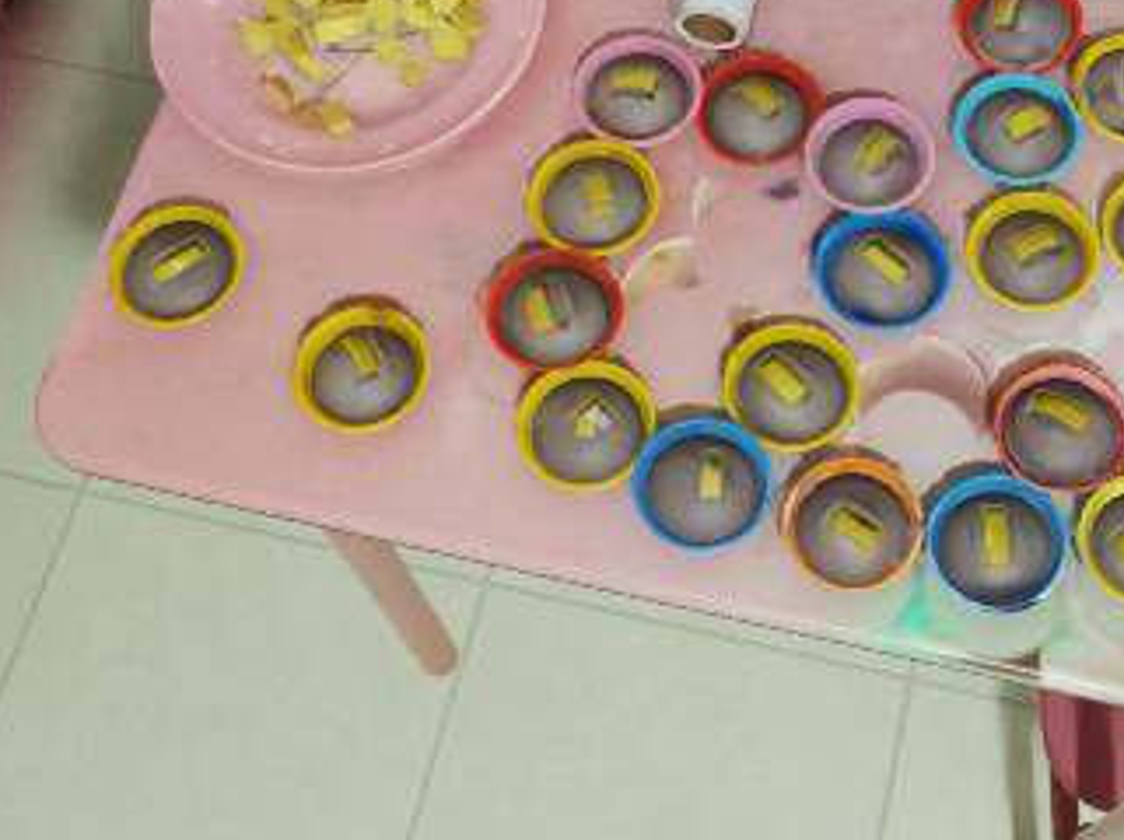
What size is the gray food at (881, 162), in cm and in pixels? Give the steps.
Physical span ≈ 6.0 cm
Edge pixels: (819, 162), (920, 162)
Span in the image = 920 - 819 = 101 px
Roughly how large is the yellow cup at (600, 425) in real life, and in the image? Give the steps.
Physical span ≈ 7.6 cm
Edge pixels: (518, 425), (654, 425)
Span in the image = 654 - 518 = 136 px
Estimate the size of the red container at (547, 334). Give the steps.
Physical span ≈ 7.9 cm
Edge pixels: (483, 309), (622, 309)
Span in the image = 622 - 483 = 139 px
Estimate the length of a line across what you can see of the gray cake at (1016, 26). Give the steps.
Physical span ≈ 6.3 cm
Edge pixels: (966, 26), (1070, 26)
Span in the image = 1070 - 966 = 104 px
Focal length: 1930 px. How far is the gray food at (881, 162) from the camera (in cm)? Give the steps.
Depth = focal length × physical span / span in the image = 1930 × 6.0 / 101 = 114.7 cm
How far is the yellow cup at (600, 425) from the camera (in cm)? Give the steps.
Depth = focal length × physical span / span in the image = 1930 × 7.6 / 136 = 107.9 cm
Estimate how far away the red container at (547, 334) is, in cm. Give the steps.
Depth = focal length × physical span / span in the image = 1930 × 7.9 / 139 = 109.7 cm
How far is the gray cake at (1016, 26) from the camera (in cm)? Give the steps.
Depth = focal length × physical span / span in the image = 1930 × 6.3 / 104 = 116.9 cm
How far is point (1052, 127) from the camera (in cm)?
115.0
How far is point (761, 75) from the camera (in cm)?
117.3
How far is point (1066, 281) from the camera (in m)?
1.11
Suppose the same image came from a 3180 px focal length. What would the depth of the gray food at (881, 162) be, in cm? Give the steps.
Depth = focal length × physical span / span in the image = 3180 × 6.0 / 101 = 188.9 cm
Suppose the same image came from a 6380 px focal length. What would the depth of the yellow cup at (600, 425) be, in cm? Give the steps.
Depth = focal length × physical span / span in the image = 6380 × 7.6 / 136 = 356.5 cm
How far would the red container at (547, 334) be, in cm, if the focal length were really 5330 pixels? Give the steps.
Depth = focal length × physical span / span in the image = 5330 × 7.9 / 139 = 302.9 cm
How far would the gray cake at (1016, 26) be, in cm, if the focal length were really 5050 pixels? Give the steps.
Depth = focal length × physical span / span in the image = 5050 × 6.3 / 104 = 305.9 cm
